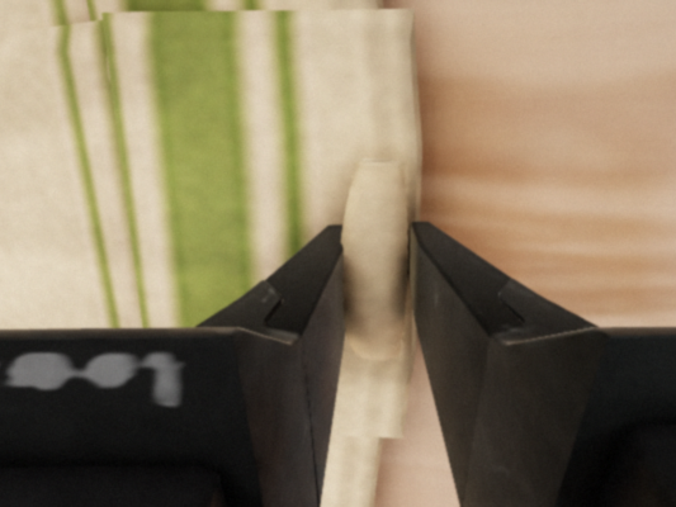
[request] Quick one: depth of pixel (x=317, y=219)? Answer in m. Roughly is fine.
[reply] Approximately 0.11 m
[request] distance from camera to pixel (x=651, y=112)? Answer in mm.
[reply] Approximately 109 mm
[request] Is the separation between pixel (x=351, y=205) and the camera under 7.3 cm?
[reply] No
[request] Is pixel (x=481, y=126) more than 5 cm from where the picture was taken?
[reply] Yes
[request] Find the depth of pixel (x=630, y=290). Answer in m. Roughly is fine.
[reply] Approximately 0.12 m
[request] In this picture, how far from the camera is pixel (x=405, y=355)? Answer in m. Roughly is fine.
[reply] Approximately 0.12 m
